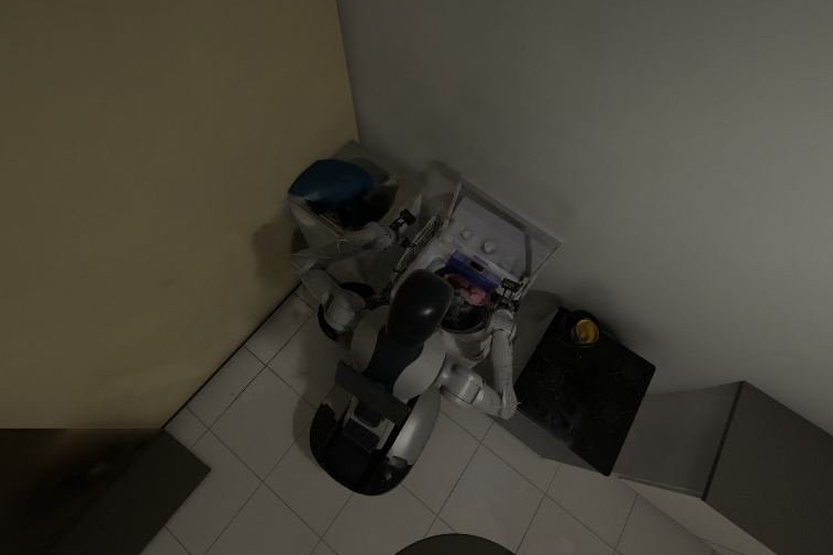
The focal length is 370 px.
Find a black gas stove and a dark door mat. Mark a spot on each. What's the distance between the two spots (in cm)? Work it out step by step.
Black gas stove: pixel (555, 419), depth ~ 165.2 cm
Dark door mat: pixel (171, 465), depth ~ 218.0 cm
Difference across the image ~ 212.6 cm
Depth difference = 218.0 - 165.2 = 52.8 cm
Distance = sqrt(difference across the image**2 + depth difference**2) = sqrt(212.6**2 + 52.8**2) = 219.1 cm
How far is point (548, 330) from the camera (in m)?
1.837
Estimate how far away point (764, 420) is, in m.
1.630
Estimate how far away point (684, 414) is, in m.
1.964
